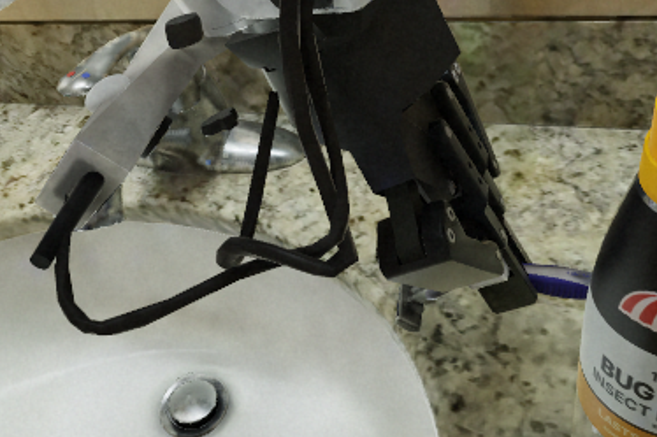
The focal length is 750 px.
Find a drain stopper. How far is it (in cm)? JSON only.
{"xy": [190, 397], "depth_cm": 55.0}
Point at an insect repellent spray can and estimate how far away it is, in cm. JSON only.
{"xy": [643, 379], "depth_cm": 21.0}
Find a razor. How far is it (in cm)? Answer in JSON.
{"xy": [564, 283], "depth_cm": 32.7}
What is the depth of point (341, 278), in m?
0.428
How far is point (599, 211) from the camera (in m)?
0.422
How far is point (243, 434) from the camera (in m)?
0.526
